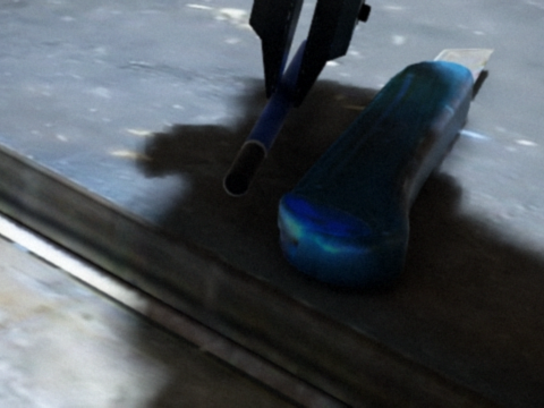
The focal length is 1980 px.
Is point (124, 338) farther from the camera than point (475, 86)? -> nope
The blue utility knife seen at (408, 128) is less than 30 centimetres from camera, true? -> nope
Please tell me the depth of point (27, 188) as seen from the camera. (in cm) Digits only. -> 59.4
I need to know which is nearer the camera, point (500, 101) or point (67, 304). -> point (67, 304)
Tell me if the blue writing utensil seen at (262, 129) is nearer to the camera than 30 centimetres. -> nope
